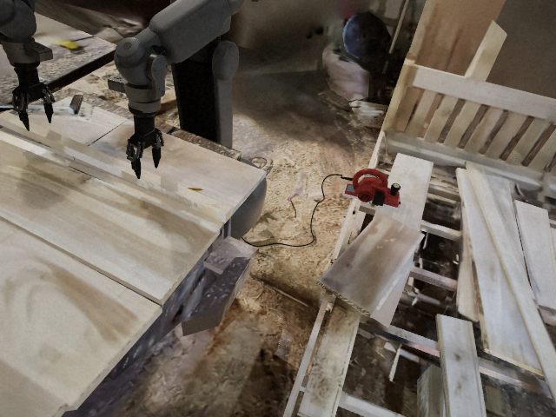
Question: How far is pixel (370, 270) from where the picture was taken (m)?
Answer: 1.47m.

Question: Is the long narrow pale wooden strip located at (55, 142) more in the foreground than the wide pale slat located at (509, 346)? Yes or no?
Answer: Yes.

Question: How do pixel (62, 176) and pixel (547, 334) compare, which is closer to the camera?
Answer: Pixel (62, 176).

Question: which is nearer, pixel (81, 127) or pixel (425, 280)
Answer: Pixel (81, 127).

Question: How far off is the short wide board located at (377, 262) from the long narrow pale wooden strip located at (55, 142) (m)?
Answer: 1.19m.

Question: For this image, determine the depth of the short wide board located at (377, 262). [m]
Answer: 1.50m.

Question: what is distance between pixel (398, 201) and the wide pale slat located at (509, 346)
[m]
Answer: 0.72m.

